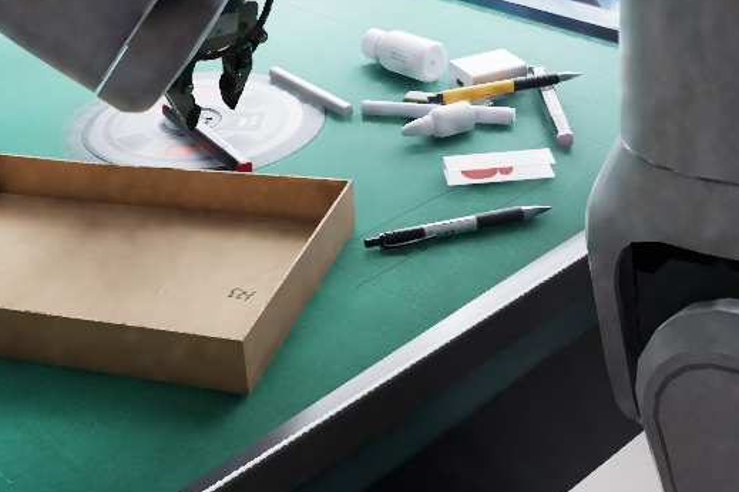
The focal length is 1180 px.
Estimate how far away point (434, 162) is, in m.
1.002
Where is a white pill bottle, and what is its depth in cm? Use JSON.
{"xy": [397, 54], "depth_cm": 114.8}
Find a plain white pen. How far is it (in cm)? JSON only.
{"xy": [341, 108], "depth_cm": 108.7}
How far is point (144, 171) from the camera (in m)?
0.937
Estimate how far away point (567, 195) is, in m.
0.940
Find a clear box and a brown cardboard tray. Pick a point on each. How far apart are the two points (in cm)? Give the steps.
Clear box: pixel (472, 164), depth ≈ 96.7 cm
Brown cardboard tray: pixel (239, 270), depth ≈ 86.1 cm
Gap in the image plane ≈ 19.8 cm
Depth gap = 96.7 - 86.1 = 10.6 cm
Total distance = √(gap in the image plane² + depth gap²) = √(19.8² + 10.6²) = 22.5 cm
